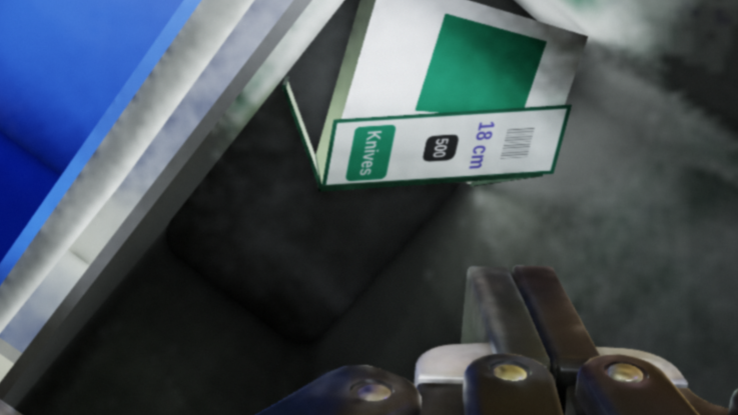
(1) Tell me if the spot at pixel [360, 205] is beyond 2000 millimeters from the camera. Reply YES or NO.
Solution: NO
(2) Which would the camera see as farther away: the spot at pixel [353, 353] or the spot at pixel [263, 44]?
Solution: The spot at pixel [353, 353] is deeper.
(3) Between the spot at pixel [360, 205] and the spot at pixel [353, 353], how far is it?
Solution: Best guess: 147 millimeters.
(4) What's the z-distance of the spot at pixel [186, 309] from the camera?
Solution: About 814 millimeters.
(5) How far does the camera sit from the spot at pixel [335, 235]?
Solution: Approximately 867 millimeters.
